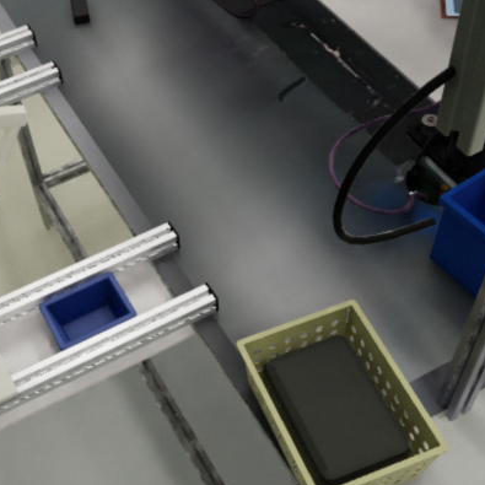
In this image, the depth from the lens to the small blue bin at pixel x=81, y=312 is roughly 1113 mm.
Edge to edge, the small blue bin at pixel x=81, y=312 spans 111 mm.
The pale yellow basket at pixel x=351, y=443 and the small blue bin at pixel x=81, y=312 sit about 415 mm from each other.
